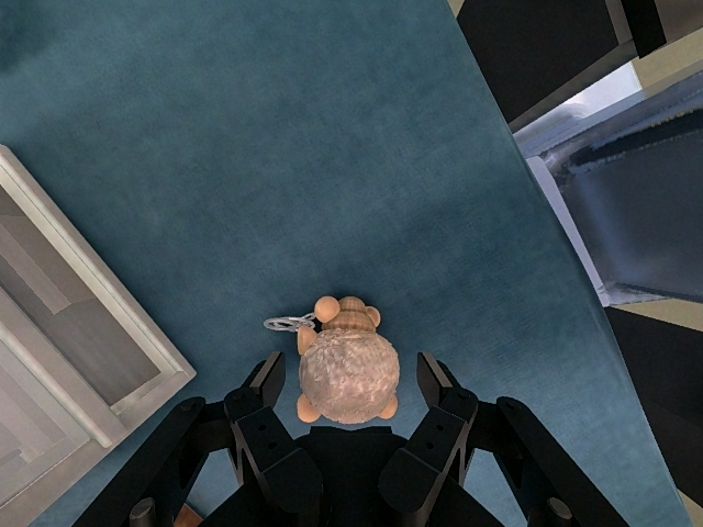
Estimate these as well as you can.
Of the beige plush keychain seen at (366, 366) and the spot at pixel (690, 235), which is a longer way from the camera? The spot at pixel (690, 235)
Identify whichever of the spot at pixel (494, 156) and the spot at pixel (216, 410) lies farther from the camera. The spot at pixel (494, 156)
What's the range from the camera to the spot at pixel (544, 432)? 85mm
